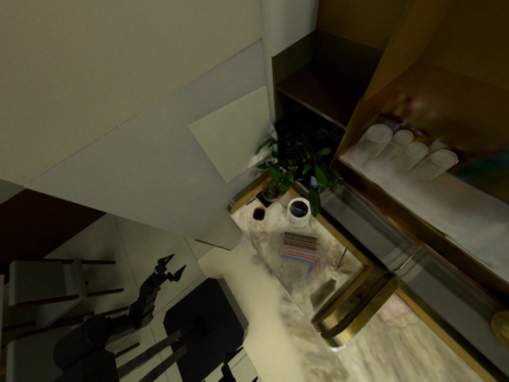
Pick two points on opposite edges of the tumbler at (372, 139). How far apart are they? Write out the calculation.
Physical size ≈ 7.5 cm
Edges: (364, 133), (384, 147)
Apparent size = √((384 - 364)² + (147 - 133)²) = 24 px
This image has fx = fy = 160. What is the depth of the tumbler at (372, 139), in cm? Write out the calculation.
Distance = focal length · physical size / apparent size = 160 · 7.5 / 24 = 50.0 cm
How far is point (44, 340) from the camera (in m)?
1.136
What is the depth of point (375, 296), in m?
0.721
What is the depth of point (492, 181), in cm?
42.3
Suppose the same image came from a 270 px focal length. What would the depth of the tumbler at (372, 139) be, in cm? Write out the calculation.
Distance = focal length · physical size / apparent size = 270 · 7.5 / 24 = 84.4 cm
